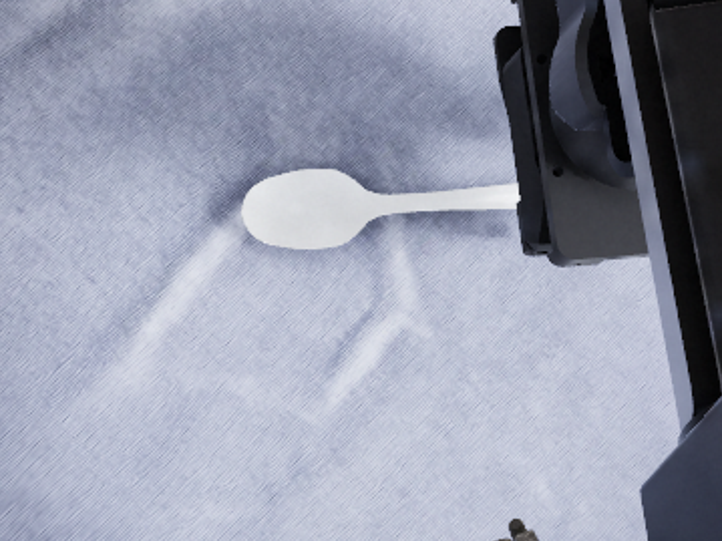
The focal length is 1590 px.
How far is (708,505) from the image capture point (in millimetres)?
333

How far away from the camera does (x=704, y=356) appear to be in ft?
1.144

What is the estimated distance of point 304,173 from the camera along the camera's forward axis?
2.078 feet

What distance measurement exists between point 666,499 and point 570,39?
196 millimetres

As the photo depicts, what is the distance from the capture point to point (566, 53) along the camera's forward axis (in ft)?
1.666

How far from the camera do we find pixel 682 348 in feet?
1.157

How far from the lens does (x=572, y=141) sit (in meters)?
0.533

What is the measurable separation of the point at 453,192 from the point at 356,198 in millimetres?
39

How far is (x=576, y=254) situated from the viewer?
0.535 meters

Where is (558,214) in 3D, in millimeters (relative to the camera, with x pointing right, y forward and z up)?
(67, 537, 19)

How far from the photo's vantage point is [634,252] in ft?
1.770

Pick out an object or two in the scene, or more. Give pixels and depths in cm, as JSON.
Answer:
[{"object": "white plastic spoon", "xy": [278, 204], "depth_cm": 63.3}]

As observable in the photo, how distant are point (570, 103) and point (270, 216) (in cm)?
16.5

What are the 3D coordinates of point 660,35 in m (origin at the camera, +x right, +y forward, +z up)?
(0.072, 0.379, 0.056)
